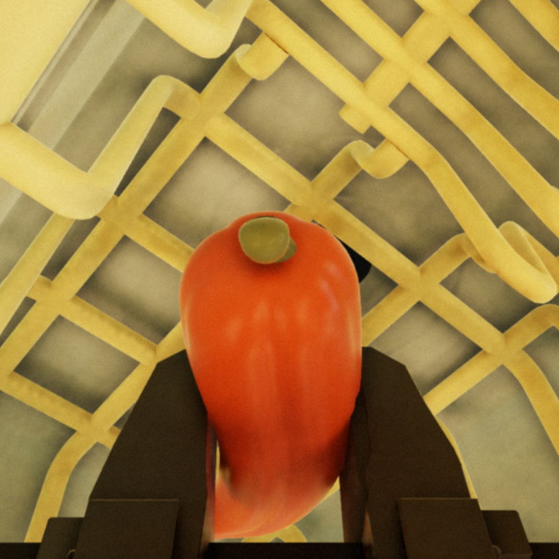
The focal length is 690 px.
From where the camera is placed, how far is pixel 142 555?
86 millimetres

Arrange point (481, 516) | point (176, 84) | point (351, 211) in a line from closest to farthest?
point (481, 516) < point (176, 84) < point (351, 211)

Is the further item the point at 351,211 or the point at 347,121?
the point at 351,211

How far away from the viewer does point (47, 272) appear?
0.143 meters

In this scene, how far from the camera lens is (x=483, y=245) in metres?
0.092

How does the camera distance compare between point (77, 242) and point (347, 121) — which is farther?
point (77, 242)

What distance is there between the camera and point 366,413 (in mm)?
109

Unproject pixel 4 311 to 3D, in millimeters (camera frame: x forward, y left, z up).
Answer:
(86, 35, -4)

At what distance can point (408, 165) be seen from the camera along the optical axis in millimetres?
132

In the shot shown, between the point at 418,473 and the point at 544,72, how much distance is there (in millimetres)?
74

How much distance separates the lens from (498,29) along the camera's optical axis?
0.118 m

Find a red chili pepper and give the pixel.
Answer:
[295, 316]

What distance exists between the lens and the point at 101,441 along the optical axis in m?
0.157

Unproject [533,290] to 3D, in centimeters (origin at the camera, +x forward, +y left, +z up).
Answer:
(9.0, -3.3, -0.1)

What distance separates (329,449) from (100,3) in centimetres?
7.2

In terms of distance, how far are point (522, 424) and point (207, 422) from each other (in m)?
0.080

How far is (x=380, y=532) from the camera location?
0.295 feet

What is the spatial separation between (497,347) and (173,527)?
8.3cm
